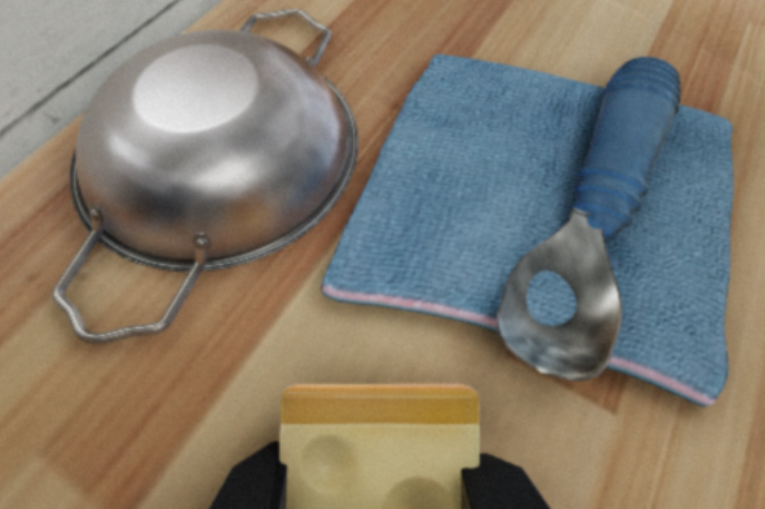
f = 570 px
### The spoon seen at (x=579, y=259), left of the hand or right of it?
Right.

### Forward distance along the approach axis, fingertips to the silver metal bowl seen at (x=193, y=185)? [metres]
0.059 m.

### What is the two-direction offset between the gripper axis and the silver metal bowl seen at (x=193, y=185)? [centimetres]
Left by 5.1 cm, then up by 4.9 cm.

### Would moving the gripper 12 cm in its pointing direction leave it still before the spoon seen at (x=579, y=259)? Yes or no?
No.

